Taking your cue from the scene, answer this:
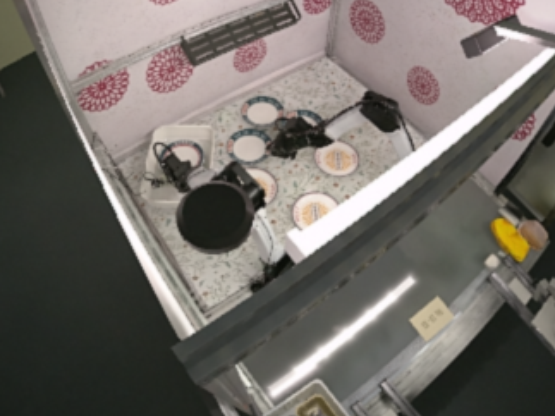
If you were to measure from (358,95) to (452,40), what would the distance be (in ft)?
1.744

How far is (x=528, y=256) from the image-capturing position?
134.0 cm

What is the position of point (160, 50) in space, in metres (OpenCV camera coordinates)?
(-0.396, -0.532, 1.260)

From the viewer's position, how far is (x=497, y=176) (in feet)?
4.797

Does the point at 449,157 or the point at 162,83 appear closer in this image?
the point at 449,157

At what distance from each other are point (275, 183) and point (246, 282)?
38.6 centimetres

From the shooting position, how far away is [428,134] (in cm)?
165.8

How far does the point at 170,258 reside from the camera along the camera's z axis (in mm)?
1339

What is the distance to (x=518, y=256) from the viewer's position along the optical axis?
1.316m

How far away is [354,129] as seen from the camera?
1.623 meters

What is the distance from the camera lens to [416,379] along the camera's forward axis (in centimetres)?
113.6

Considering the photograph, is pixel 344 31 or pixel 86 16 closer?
pixel 86 16

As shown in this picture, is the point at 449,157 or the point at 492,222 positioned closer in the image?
the point at 449,157

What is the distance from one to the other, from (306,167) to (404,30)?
2.258ft

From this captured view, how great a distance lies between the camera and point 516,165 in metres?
1.316

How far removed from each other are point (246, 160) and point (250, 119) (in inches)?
8.38

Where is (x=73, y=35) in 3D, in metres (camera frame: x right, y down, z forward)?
(-0.614, -0.512, 1.025)
